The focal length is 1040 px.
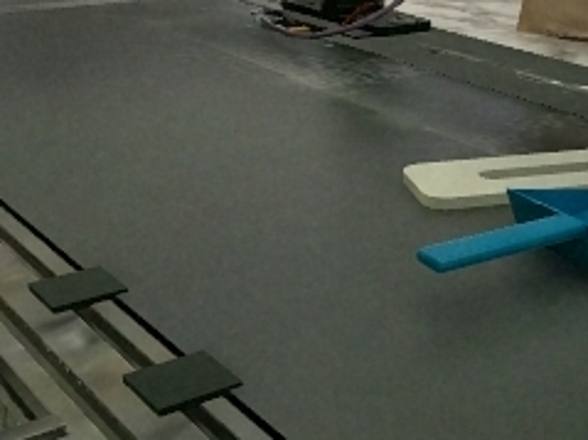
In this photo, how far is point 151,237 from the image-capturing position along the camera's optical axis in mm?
576

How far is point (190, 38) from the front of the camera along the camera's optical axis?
108.7 cm

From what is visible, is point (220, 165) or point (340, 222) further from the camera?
point (220, 165)

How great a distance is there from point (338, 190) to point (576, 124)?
22.3cm

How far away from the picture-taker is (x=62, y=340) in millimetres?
468

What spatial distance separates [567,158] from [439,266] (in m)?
0.233

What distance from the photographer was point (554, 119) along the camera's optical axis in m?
0.771

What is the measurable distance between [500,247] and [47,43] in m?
0.712

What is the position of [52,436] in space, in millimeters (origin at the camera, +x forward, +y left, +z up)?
(399, 89, -81)

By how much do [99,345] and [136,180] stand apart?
0.722 feet

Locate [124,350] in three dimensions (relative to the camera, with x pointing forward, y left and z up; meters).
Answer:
(0.475, 0.075, -0.059)

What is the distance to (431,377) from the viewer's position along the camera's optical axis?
0.415 metres

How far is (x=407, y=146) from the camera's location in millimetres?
718

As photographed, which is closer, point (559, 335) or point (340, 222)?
point (559, 335)

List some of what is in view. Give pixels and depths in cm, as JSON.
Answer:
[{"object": "white slotted plate", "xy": [483, 188], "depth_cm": 60.8}]

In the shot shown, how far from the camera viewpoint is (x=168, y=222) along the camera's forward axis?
596 mm

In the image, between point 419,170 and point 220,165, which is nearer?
point 419,170

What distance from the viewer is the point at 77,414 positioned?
0.408m
